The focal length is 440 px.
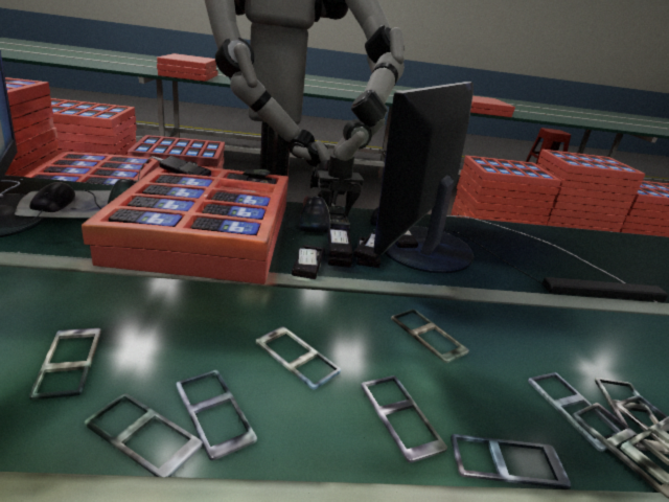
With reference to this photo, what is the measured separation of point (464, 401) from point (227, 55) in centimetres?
99.2

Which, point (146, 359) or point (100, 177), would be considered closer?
point (146, 359)

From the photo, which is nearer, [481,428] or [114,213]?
[481,428]

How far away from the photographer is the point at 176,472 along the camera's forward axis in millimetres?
448

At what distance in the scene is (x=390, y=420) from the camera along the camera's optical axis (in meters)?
0.540

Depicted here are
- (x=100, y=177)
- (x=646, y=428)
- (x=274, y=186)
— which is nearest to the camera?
(x=646, y=428)

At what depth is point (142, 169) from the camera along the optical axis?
1369 mm

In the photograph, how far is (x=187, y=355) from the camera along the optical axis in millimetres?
600

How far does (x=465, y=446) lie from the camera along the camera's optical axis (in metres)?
0.520

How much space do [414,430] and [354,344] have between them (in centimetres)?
16.5

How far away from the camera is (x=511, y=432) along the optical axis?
1.793ft

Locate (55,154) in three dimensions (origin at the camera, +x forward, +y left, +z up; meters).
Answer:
(1.519, 0.956, 0.332)

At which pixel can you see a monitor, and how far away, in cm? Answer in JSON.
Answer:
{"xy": [413, 157], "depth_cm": 72.7}

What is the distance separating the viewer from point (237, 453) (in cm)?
47.5

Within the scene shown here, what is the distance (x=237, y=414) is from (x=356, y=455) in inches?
5.73

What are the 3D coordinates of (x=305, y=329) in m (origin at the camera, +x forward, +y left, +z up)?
(0.680, 0.044, -0.121)

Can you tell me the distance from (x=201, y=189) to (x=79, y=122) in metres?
1.276

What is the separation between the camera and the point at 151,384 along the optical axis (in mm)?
547

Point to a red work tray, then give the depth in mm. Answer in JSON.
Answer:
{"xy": [138, 251], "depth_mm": 744}
